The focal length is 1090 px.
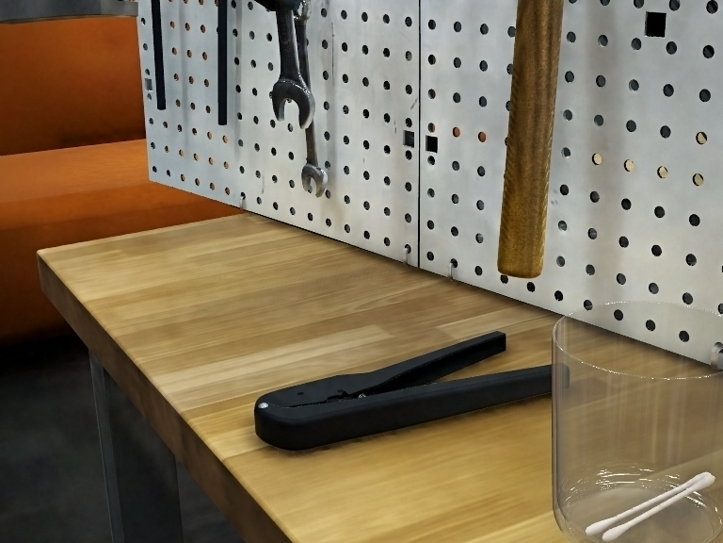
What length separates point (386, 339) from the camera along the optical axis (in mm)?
738

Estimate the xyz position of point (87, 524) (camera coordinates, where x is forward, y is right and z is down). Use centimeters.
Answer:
(189.2, -47.8, 44.0)

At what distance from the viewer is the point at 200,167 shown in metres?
1.076

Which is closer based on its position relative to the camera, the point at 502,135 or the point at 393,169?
the point at 502,135

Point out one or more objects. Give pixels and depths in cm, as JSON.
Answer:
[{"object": "small wrench", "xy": [313, 163], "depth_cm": 90.8}, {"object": "hammer", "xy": [538, 23], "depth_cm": 64.9}, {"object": "large wrench", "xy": [294, 80], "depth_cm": 77.5}]

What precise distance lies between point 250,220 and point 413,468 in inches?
19.07

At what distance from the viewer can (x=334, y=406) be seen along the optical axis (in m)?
0.601

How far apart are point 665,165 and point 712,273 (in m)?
0.072

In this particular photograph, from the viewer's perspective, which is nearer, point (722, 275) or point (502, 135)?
point (722, 275)

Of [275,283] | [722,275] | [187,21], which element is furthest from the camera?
[187,21]

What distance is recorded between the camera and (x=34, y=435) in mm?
2213

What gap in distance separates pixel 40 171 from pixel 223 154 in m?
1.691

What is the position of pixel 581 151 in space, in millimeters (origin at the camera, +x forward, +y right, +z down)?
(719, 145, -79)

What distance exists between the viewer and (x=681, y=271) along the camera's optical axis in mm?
679

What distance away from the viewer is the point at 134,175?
8.302ft

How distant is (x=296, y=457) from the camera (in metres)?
0.590

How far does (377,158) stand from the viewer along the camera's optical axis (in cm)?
87.6

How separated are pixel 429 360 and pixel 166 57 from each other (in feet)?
1.775
